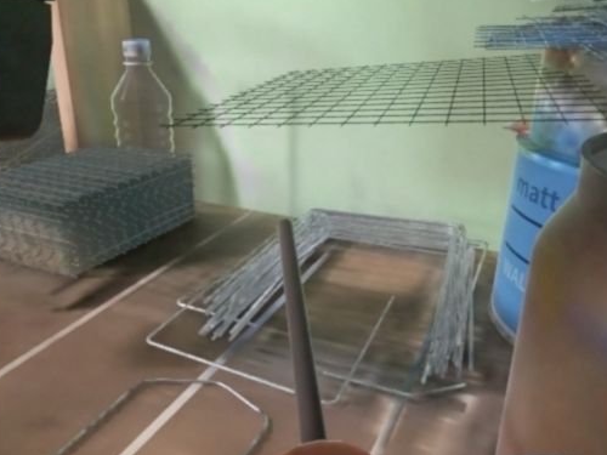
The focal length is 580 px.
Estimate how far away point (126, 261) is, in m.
0.412
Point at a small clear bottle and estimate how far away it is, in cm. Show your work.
Position in the image: (132, 115)
Edge pixels: (113, 110), (170, 107)
Apparent size = √((170 - 113)² + (110 - 107)²) = 57 px
True size ≈ 4.6 cm
Distance from the camera = focal length · true size / apparent size = 580 · 4.6 / 57 = 46.8 cm
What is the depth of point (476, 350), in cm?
31.7
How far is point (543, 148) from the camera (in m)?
0.298
